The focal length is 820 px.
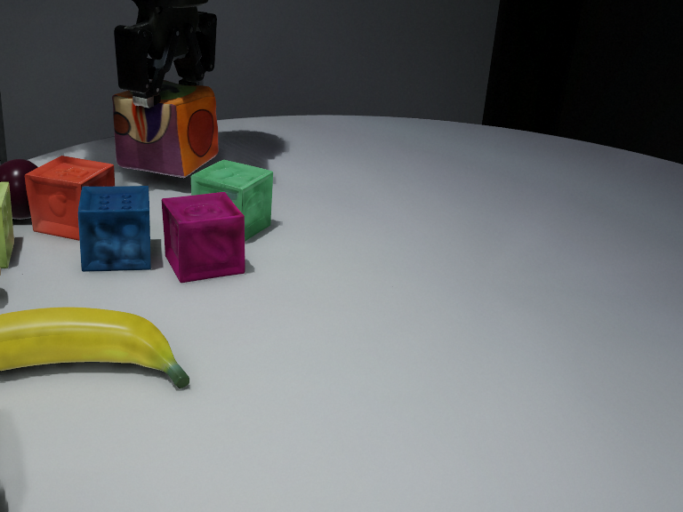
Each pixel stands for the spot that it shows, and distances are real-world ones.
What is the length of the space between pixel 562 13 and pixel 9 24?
1093 millimetres

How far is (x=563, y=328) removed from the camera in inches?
24.96

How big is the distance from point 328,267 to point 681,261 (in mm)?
337

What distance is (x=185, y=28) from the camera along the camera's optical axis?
800mm

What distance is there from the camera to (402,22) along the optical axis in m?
1.643

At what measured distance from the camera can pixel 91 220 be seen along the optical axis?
25.19 inches

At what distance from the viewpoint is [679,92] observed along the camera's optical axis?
4.649 feet

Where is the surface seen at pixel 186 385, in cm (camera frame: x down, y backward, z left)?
(8.2, -52.2, 9.9)

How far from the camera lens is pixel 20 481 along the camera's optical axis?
17.13 inches

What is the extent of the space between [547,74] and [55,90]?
39.88 inches

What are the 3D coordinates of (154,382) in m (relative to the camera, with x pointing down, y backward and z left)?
(0.081, -0.526, 0.120)

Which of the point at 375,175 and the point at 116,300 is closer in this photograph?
the point at 116,300

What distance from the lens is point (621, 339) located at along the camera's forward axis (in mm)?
626

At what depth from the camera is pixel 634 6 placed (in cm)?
153.7

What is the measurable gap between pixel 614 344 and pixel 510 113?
1.248m

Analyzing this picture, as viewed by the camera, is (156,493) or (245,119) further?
(245,119)

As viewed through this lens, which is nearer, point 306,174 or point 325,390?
point 325,390
